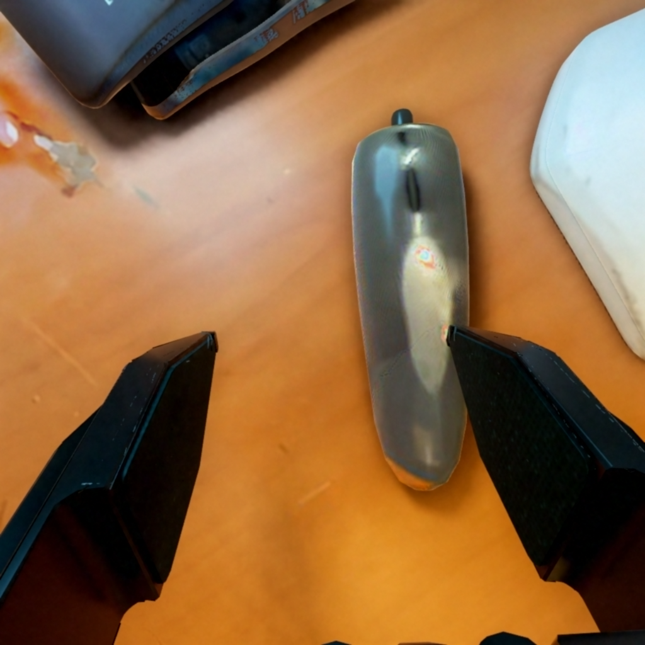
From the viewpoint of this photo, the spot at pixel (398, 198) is 12.4 cm away.
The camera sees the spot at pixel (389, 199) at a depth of 12.5 cm.
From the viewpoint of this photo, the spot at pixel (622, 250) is 12.7 cm away.
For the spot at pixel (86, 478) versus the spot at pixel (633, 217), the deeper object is the spot at pixel (633, 217).
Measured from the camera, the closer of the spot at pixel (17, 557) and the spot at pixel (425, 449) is the spot at pixel (17, 557).
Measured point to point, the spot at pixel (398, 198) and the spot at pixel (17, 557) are 11.8 cm apart.
